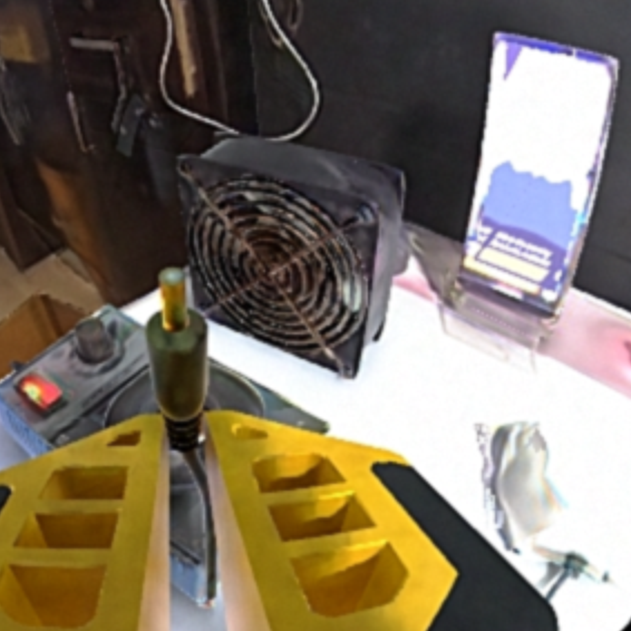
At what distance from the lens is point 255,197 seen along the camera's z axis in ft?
0.98

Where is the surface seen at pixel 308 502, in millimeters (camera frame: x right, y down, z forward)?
(0, 23, 64)

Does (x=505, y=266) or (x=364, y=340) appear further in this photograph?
(x=505, y=266)

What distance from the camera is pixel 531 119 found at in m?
0.28

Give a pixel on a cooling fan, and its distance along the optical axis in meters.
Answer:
(313, 273), 0.279 meters

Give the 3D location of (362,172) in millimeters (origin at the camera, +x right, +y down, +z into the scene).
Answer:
(25, -71, 262)

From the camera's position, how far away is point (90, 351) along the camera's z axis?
25.5cm

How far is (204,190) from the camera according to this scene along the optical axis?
27.9cm

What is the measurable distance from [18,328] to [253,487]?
30.71 inches

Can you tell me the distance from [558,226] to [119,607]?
31.3 cm

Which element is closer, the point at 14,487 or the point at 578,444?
the point at 14,487

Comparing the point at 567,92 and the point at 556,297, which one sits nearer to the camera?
the point at 567,92

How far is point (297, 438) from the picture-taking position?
0.264 ft

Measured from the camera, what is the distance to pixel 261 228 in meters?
0.28

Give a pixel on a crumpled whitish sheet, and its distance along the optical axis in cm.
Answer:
(562, 462), 23.1 cm

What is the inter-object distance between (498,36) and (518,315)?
0.17m

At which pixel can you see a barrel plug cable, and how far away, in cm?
(181, 335), 6.9 cm

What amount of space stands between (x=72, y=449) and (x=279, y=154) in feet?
0.75

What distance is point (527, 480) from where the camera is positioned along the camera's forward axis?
9.64 inches

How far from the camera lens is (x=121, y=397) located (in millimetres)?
227

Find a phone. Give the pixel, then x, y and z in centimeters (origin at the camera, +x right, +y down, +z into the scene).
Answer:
[569, 108], at (14.9, -10.6, 26.1)
